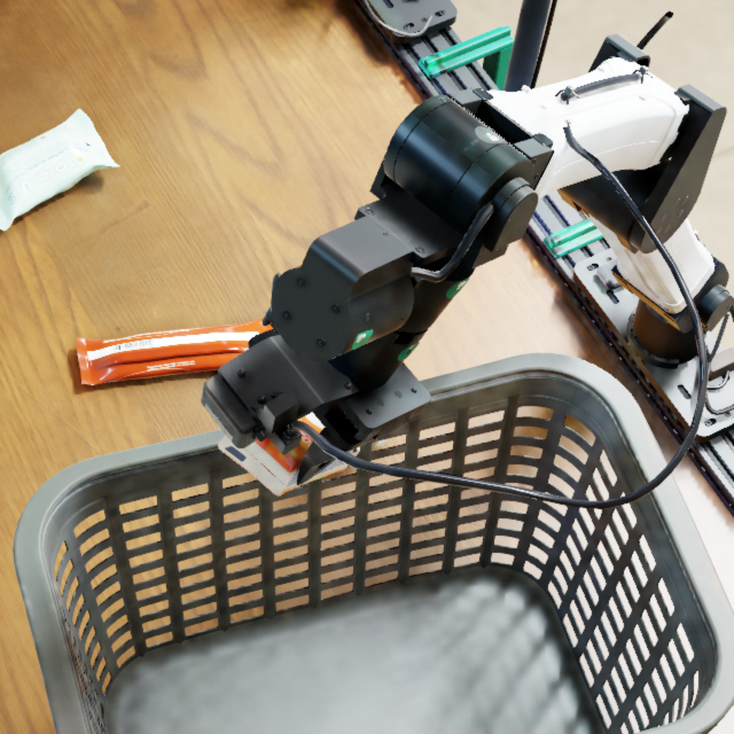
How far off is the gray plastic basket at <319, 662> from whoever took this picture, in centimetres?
155cm
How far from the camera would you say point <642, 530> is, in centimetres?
138cm
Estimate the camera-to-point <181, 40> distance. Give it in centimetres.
193cm
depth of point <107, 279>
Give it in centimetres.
177cm
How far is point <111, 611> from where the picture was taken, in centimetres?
159cm
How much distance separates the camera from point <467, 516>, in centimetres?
152cm
